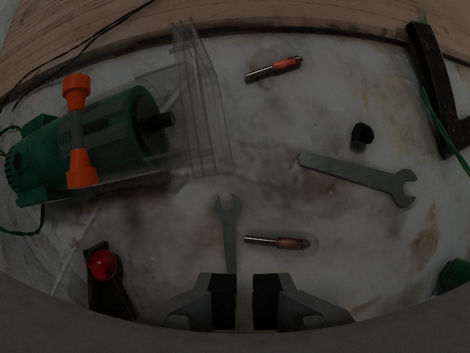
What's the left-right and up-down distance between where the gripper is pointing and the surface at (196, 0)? Left: 4.6cm and up: 22.1cm.
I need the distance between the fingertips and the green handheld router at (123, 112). 11.5cm.
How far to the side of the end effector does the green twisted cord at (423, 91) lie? Right: 20.9cm.
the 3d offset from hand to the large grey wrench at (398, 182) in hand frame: Right: 16.0cm, up: 3.7cm and forward: 10.6cm.
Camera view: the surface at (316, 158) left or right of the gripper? Right.
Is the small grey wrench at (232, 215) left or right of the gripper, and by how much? Left: 0.9cm.
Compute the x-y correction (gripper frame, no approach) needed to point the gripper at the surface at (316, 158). Right: 6.5cm and up: 6.0cm.
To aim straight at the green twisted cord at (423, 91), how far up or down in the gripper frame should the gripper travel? Up: 14.2cm.
